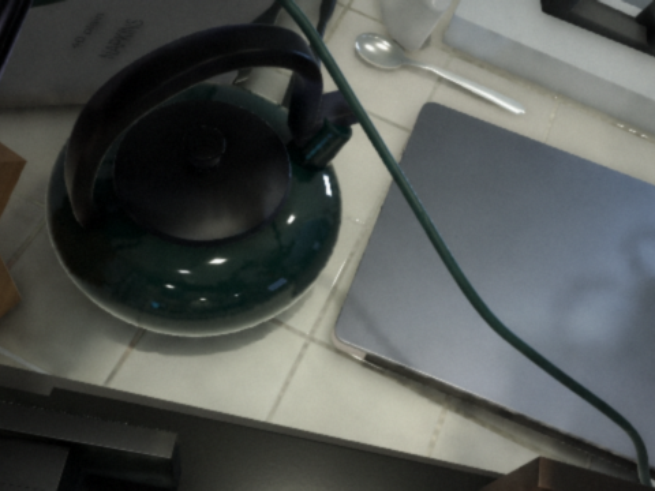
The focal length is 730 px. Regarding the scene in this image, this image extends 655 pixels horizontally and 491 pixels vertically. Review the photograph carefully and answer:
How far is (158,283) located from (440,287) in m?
0.219

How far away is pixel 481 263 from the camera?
0.579 metres

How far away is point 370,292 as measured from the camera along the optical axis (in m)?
0.552

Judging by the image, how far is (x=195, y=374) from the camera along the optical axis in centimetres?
51.8

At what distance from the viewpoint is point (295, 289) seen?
495 millimetres

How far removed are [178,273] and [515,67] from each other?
1.344 feet

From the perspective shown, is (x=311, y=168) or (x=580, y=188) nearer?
(x=311, y=168)

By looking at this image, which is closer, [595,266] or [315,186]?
[315,186]

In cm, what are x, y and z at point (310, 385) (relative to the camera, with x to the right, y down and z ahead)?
(-1.2, 10.1, 52.7)

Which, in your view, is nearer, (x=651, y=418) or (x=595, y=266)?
(x=651, y=418)

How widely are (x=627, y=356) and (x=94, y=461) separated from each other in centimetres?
45.9

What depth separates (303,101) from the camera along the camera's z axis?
0.471m

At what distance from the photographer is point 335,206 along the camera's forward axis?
0.521 metres

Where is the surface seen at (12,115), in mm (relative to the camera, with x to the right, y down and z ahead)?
(-260, -108, 599)

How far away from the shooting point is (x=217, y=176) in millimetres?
478

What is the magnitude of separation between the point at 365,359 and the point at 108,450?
1.155ft

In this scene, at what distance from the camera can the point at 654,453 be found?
20.63 inches
